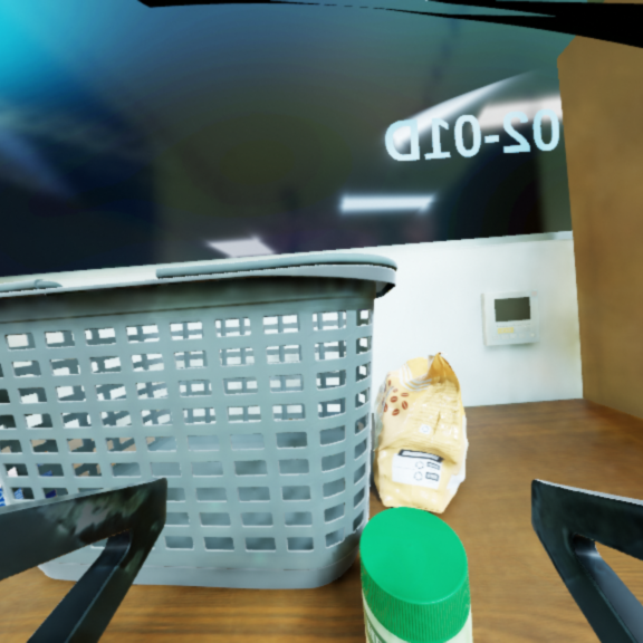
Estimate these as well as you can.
**Question:** Is the grey plastic basket at pixel (290, 492) beyond where the jaws end up after a 500 millimetres advance along their pointing direction?
[A] Yes
[B] No
**Answer:** B

**Question:** The grey plastic basket at pixel (290, 492), left or right of the fingertips, and how much?
[A] 63 millimetres left
[B] 63 millimetres right
**Answer:** A

**Question:** Give the lateral move that would center the gripper on the surface at (135, 584).
[A] 195 millimetres right
[B] 195 millimetres left
**Answer:** B

